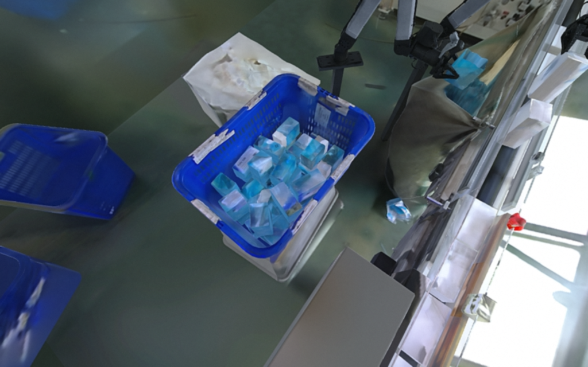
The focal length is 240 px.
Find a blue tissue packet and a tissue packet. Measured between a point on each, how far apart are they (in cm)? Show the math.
Blue tissue packet: at (473, 67), depth ≈ 89.6 cm
Tissue packet: at (262, 214), depth ≈ 86.7 cm
Difference across the image ≈ 94.4 cm
Depth difference = 89.6 − 86.7 = 2.9 cm
Straight-line distance = √(difference across the image² + depth difference²) = √(94.4² + 2.9²) = 94.4 cm
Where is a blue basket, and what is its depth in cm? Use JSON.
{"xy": [97, 186], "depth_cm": 142.9}
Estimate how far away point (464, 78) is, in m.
0.940
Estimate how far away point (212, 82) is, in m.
1.634
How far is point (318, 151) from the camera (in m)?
1.126
